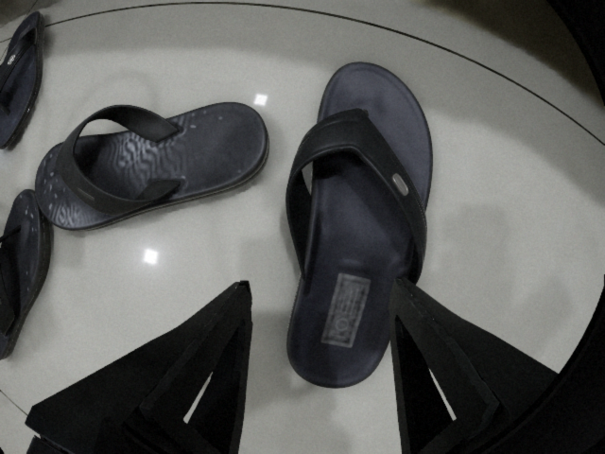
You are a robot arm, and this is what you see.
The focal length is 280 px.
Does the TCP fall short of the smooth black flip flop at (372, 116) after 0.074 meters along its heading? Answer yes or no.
yes
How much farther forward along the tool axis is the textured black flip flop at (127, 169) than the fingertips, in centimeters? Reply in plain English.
Ignoring sideways offset, the textured black flip flop at (127, 169) is ahead of the fingertips along the tool axis by 13.5 centimeters.
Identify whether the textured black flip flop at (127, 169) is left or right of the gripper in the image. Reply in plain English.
For alignment with the textured black flip flop at (127, 169), the direction of travel is left.
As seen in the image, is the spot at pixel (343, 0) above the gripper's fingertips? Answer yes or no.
Yes.
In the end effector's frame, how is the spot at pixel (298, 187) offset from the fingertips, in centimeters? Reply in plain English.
The TCP reaches the spot at pixel (298, 187) after a tool-frame translation of 1.4 centimeters left, 1.1 centimeters down and 11.7 centimeters forward.
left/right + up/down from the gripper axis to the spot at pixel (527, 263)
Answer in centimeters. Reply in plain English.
Aligning the claw with the spot at pixel (527, 263) in the gripper's own frame takes 22.9 centimeters right and 8.2 centimeters down.
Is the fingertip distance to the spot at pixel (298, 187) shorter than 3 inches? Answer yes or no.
no
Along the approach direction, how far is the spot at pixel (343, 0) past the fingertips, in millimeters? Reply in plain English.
To be level with the spot at pixel (343, 0), the gripper must still advance 278 millimeters.
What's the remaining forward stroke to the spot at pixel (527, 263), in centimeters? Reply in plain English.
Depth-wise, along the approach, the spot at pixel (527, 263) lies in front of the fingers by 11.5 centimeters.
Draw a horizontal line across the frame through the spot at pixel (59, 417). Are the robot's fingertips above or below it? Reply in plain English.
The robot's fingertips appear above the spot at pixel (59, 417) in the frame.
